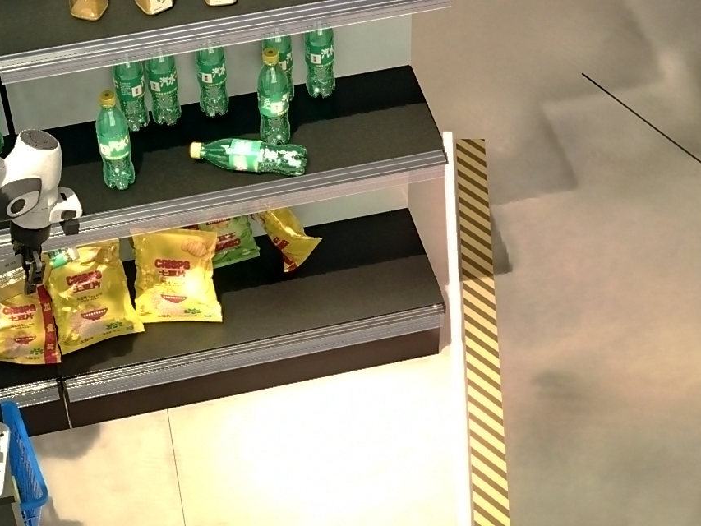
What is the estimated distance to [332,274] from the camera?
382.1 centimetres

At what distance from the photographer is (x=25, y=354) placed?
3626mm

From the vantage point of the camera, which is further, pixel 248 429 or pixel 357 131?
pixel 248 429

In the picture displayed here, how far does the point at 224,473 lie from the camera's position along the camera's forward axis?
12.135 feet

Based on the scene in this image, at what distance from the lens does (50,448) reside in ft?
12.307

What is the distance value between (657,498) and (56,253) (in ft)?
4.564

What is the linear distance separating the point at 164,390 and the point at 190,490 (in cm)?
24.1

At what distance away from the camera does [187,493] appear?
144.26 inches

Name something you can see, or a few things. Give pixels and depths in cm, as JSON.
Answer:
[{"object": "green soda bottle", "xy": [108, 119], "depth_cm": 325.9}]

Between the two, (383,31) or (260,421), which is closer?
(383,31)

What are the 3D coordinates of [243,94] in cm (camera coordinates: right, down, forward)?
(-22.5, -35.4, 358.5)

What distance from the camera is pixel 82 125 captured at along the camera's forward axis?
11.570ft

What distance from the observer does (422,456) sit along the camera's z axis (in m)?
3.724

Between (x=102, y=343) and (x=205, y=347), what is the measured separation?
0.226m

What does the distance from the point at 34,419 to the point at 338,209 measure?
32.82 inches

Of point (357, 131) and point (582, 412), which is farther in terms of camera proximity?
point (582, 412)

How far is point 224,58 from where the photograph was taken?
344.4cm

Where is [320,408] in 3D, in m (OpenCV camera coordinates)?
(-0.068, 0.327, 3.818)
